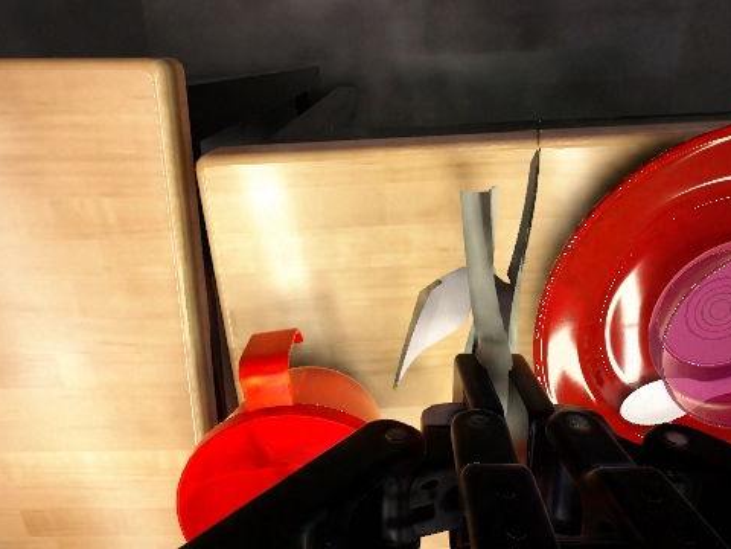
Looking through the camera, the spot at pixel (121, 446) is about 16 inches away.
The camera is separated from the white napkin at (462, 287) by 11 inches.
In camera coordinates, the spot at pixel (442, 145) has a depth of 13 inches.
The distance between the lens and the spot at pixel (57, 186) is 13 inches.
